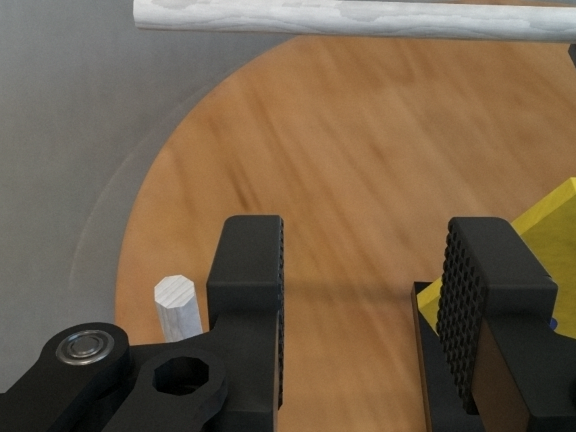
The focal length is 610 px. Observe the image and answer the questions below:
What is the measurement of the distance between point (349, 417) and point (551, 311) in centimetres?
24.8

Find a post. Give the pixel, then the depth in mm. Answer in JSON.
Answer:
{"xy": [178, 328], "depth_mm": 256}

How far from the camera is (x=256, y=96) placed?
47.1 cm

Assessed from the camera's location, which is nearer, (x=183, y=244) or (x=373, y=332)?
(x=373, y=332)

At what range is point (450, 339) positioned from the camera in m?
0.080

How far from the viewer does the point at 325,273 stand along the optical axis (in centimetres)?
35.7

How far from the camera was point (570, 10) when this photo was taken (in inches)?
8.10

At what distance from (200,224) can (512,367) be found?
33.2 centimetres

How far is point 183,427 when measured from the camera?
47 mm

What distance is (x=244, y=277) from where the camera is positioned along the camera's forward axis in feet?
0.217

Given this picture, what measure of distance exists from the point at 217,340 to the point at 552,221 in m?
0.132

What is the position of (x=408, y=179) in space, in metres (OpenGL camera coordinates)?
(0.081, 0.024, -0.410)

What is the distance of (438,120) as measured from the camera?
453 mm

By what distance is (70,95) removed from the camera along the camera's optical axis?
634mm

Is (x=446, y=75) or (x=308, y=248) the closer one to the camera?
(x=308, y=248)

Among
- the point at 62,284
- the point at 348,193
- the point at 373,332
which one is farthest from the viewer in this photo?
the point at 62,284

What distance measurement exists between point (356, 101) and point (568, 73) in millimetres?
180

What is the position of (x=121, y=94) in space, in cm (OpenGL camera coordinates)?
(-17.2, 12.6, -63.7)
